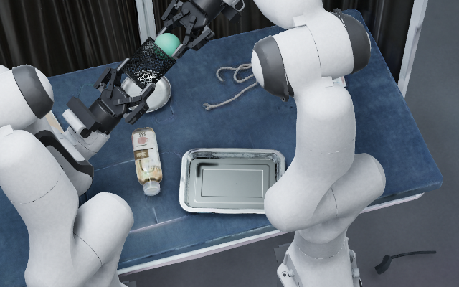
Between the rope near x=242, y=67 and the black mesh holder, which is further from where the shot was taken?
the rope

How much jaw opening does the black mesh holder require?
0.10m

